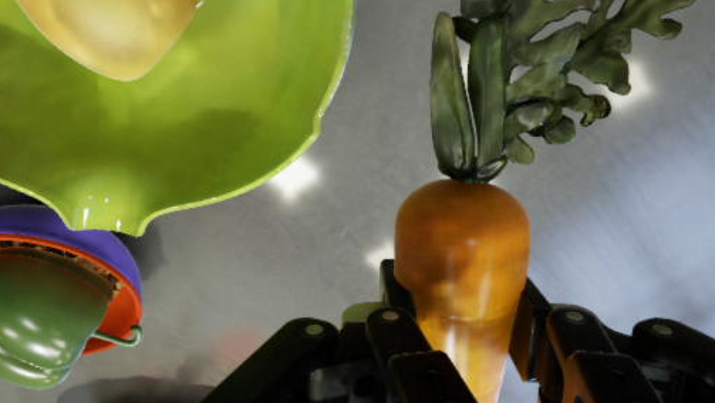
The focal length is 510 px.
Operator: How much more depth does the green bell pepper near (x=54, y=304) have than the carrot near (x=474, y=276)?
Robot: 18.1 cm
Operator: How far does the camera sit from pixel (x=695, y=178)?
Robot: 39.2 cm
Operator: How much farther off is pixel (x=84, y=110) than pixel (x=363, y=390)?
Robot: 13.6 cm
Operator: Determine whether pixel (x=688, y=118) is positioned farther from the camera than pixel (x=149, y=301). Write 1 for yes and 0 for no.
Robot: 0
Operator: Find the distance between pixel (x=54, y=373) and the camera.
Robot: 32.3 cm
Operator: what depth is pixel (x=404, y=400) at
Robot: 9.0 cm
